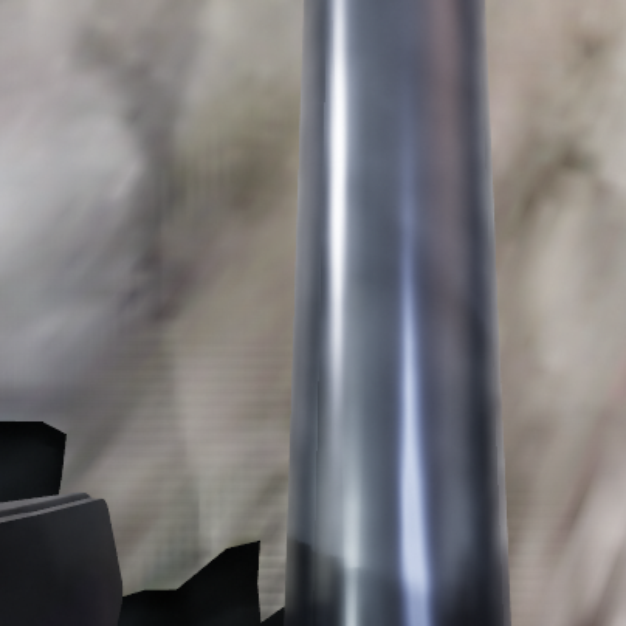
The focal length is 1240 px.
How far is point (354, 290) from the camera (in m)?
0.112
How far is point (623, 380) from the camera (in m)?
0.182
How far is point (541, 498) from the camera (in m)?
0.170
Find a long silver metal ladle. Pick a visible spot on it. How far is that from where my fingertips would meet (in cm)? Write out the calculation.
Where the fingertips would meet: at (383, 540), depth ≈ 10.2 cm
Long silver metal ladle: at (411, 42), depth ≈ 12.2 cm
Ahead = object depth − fingertip depth = 12.2 − 10.2 = 2.0 cm
Right of the fingertips ≈ 0.3 cm
Down from the fingertips ≈ -4.5 cm
Distance = √(ahead² + right² + down²) = √(2.0² + 0.3² + (-4.5)²) = 4.9 cm
